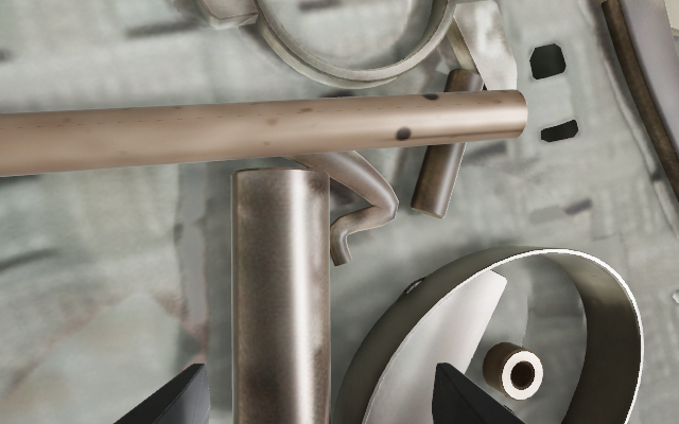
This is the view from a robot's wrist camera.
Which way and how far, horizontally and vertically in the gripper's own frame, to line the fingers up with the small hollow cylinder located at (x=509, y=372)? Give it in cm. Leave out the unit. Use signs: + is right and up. [8.0, -6.5]
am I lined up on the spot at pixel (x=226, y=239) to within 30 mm no
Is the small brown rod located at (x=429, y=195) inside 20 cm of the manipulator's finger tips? yes
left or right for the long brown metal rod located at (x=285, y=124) left
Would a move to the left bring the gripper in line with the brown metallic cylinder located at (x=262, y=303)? yes
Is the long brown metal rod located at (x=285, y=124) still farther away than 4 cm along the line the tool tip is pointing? yes
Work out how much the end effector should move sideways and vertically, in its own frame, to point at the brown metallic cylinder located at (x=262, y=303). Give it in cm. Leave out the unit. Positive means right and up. [-2.1, -1.4]
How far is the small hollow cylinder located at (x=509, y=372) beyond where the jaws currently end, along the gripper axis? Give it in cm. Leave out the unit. 7.6
